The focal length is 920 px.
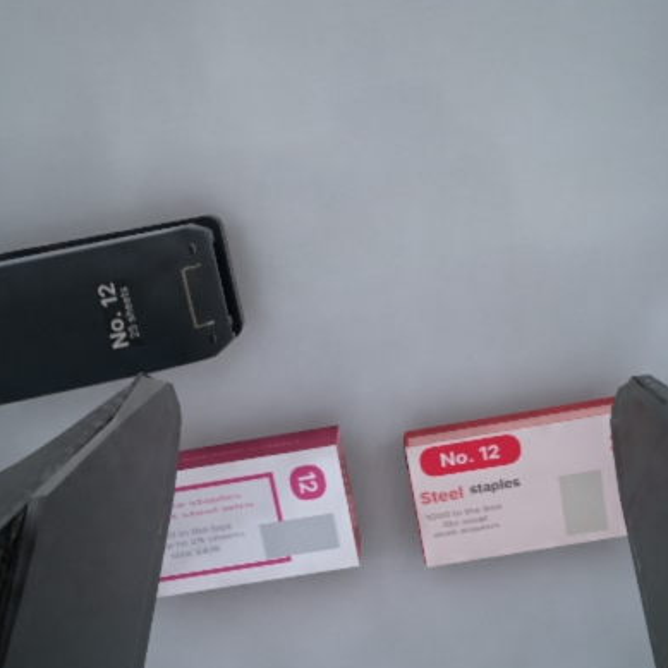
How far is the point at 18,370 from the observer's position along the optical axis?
0.214 metres

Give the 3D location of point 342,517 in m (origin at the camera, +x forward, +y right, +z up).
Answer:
(0.246, 0.002, -0.049)

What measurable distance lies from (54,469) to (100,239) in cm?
14.3

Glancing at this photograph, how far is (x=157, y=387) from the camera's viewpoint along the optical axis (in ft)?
0.462

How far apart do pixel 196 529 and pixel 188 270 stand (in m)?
0.075

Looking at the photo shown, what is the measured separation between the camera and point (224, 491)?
9.70 inches

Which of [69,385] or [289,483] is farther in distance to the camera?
[289,483]

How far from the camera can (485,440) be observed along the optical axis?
0.798 feet

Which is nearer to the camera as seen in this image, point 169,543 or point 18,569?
point 18,569

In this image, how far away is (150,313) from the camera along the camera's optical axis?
0.216 meters

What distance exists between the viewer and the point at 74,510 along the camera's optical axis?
0.337ft

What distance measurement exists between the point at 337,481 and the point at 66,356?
0.253 feet

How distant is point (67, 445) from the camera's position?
11.5 centimetres

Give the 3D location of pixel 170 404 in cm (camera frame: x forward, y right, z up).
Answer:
(14.7, -2.6, -1.1)

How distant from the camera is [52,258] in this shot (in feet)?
0.698

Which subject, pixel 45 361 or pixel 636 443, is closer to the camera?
pixel 636 443

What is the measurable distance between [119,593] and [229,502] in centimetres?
12.8
